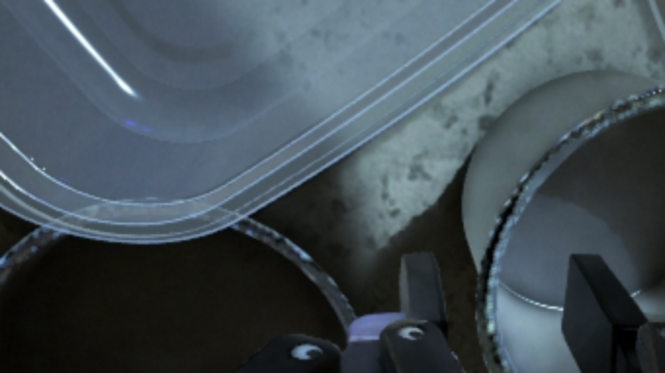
required lateral move for the spot at (216, 350) = left
tool-frame planar fingertip move to the spot at (439, 182) = 0.7 cm to the left, 0.2 cm up
jaw tips to the spot at (519, 116) forward along the approach axis = 6.1 cm
Up/down (gripper camera) from the gripper axis to the spot at (216, 350) = down
Up/down (gripper camera) from the gripper axis to the spot at (519, 116) = up
